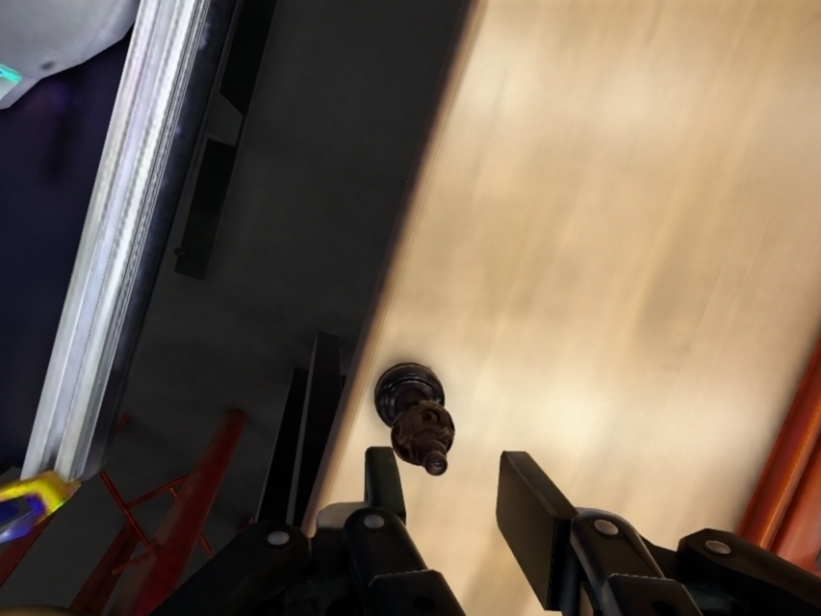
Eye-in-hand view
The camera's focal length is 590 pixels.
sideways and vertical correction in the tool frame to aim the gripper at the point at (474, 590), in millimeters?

right 31mm / down 93mm

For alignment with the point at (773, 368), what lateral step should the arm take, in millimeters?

right 150mm

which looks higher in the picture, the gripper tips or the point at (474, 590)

the gripper tips

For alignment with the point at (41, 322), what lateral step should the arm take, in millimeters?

left 192mm

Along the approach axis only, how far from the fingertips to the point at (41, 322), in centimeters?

17.3cm

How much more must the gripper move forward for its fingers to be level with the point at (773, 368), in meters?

0.082m

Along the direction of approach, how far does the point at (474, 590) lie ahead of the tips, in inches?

3.2in

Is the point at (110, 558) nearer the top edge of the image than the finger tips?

no

